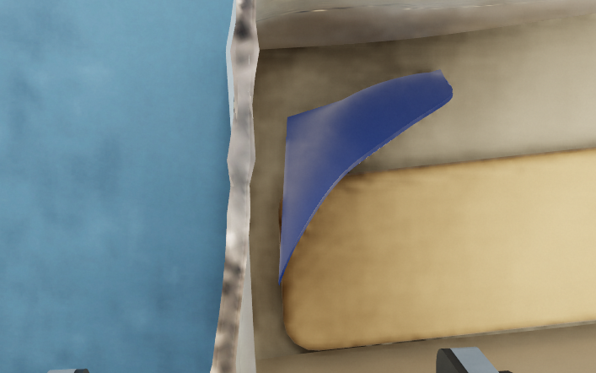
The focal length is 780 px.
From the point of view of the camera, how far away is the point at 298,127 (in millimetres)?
263

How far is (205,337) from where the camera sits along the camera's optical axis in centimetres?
29.9

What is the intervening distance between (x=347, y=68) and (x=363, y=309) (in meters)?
0.087

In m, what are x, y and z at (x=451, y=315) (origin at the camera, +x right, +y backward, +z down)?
(0.056, -0.289, 0.047)

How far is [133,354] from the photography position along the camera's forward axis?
0.298 metres

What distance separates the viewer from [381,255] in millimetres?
282

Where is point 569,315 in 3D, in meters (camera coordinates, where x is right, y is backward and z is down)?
(0.100, -0.293, 0.048)

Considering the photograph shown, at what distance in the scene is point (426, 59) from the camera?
28.3cm

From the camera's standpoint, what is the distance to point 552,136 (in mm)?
292

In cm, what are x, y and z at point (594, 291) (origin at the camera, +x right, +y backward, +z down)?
(10.8, -29.2, 3.9)

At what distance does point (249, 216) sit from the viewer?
130 mm

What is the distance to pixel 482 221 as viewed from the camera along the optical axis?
0.283 metres

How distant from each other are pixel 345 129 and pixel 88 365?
0.503ft

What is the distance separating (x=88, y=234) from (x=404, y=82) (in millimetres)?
134

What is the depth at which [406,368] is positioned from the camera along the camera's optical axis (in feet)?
0.912

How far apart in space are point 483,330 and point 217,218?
0.107 m

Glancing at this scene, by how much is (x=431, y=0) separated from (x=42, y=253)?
0.584 feet
